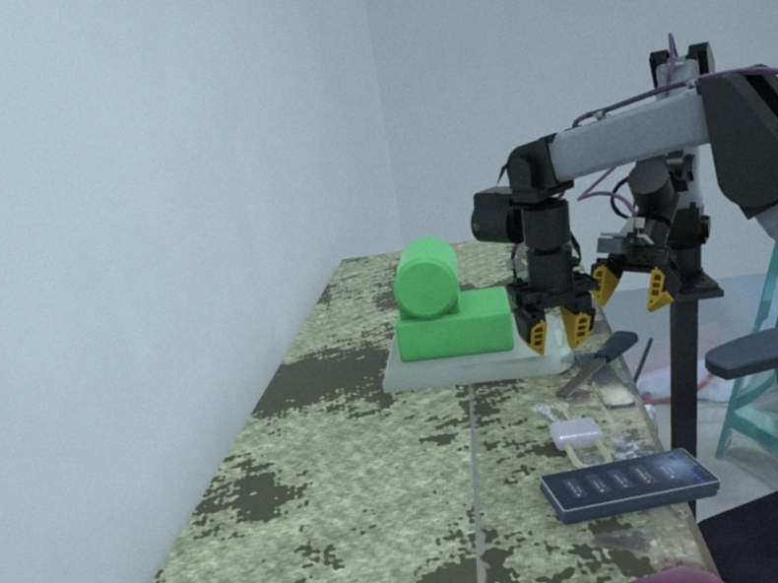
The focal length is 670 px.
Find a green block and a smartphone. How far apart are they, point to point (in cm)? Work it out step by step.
Green block: pixel (424, 335), depth ~ 111.0 cm
Smartphone: pixel (675, 486), depth ~ 71.5 cm
Difference across the image ~ 28.1 cm
Depth difference = 111.0 - 71.5 = 39.5 cm
Straight-line distance = sqrt(difference across the image**2 + depth difference**2) = sqrt(28.1**2 + 39.5**2) = 48.5 cm
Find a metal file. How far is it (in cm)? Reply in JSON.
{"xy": [611, 353], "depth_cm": 104.7}
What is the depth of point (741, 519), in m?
1.266
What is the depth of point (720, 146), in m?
0.619
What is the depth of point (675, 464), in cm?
75.2
